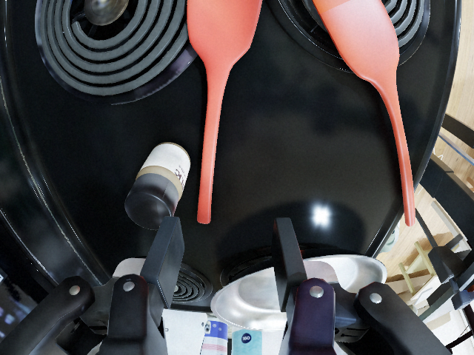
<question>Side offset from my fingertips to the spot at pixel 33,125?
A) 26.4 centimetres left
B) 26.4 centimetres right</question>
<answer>A)</answer>
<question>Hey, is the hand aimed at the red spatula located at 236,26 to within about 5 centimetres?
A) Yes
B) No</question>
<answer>B)</answer>
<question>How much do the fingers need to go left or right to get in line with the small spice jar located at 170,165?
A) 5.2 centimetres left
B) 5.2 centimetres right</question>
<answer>A)</answer>
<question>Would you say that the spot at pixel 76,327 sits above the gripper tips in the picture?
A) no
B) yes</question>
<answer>A)</answer>
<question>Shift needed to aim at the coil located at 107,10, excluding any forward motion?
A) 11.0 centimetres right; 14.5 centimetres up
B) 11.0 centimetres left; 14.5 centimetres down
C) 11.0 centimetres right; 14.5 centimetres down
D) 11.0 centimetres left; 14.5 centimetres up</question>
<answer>D)</answer>
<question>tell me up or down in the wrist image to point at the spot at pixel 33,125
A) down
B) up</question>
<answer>B)</answer>
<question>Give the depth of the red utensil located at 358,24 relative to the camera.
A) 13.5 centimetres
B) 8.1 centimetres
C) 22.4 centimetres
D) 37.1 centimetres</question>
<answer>A)</answer>
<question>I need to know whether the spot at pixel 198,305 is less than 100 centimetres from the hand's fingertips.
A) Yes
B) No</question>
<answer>A)</answer>
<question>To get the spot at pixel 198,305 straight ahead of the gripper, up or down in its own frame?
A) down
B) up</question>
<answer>A)</answer>
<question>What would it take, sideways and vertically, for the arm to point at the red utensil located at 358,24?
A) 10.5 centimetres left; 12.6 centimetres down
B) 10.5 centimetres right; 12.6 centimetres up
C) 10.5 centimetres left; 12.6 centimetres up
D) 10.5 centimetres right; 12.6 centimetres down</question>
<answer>B)</answer>
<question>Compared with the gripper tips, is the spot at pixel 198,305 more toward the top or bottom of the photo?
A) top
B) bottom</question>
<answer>B)</answer>
